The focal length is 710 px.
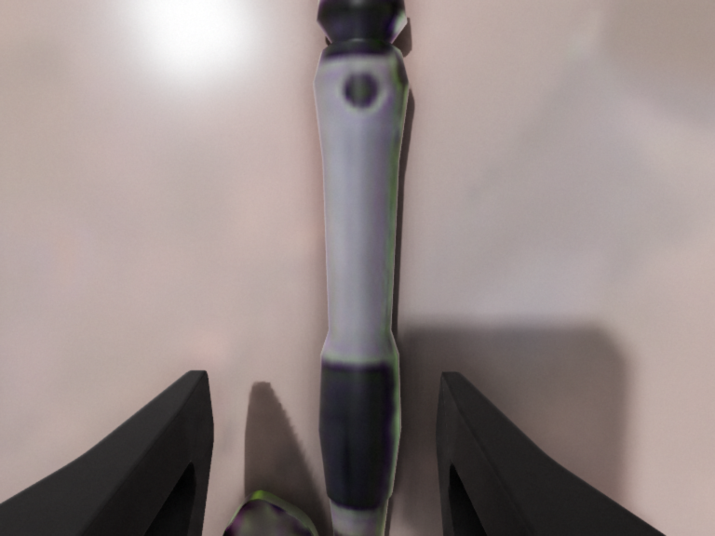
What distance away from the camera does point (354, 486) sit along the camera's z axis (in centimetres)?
13.1

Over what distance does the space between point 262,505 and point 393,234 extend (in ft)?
0.19

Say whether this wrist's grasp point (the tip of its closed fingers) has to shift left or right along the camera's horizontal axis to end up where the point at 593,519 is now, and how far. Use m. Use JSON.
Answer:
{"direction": "right", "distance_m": 0.028}

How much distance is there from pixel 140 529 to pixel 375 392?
5.7cm

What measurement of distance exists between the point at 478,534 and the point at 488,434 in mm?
22

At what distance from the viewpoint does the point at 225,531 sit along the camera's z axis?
0.14 m

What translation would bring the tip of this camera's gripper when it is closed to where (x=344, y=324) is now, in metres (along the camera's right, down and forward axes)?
(0.003, -0.011, 0.013)

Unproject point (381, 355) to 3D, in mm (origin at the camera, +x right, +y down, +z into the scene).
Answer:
(4, 16, 130)

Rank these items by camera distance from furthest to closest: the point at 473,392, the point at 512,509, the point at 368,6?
the point at 368,6 > the point at 473,392 > the point at 512,509

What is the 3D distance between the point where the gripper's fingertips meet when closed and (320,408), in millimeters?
18

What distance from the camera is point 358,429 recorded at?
0.422 feet

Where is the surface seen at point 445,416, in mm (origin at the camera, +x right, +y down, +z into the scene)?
(13, 23, 108)

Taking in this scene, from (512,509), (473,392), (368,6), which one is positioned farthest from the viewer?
(368,6)

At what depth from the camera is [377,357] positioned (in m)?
0.13

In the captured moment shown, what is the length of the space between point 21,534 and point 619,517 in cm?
5.5

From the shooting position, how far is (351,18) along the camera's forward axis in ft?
0.40

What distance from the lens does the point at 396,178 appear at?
0.426ft

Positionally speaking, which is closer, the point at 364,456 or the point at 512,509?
the point at 512,509

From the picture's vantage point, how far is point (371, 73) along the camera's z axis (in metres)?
0.12

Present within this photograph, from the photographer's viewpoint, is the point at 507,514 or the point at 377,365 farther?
the point at 377,365

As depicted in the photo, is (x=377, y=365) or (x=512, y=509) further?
(x=377, y=365)

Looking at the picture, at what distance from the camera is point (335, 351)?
13.0cm

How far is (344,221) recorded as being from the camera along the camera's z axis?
12.7 centimetres

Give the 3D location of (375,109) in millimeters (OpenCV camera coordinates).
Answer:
(3, -28, 124)

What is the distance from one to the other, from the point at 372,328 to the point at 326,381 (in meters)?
0.01

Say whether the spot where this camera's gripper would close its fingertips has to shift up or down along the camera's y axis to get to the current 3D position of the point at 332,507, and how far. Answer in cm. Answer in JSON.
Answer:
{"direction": "down", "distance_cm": 2.4}
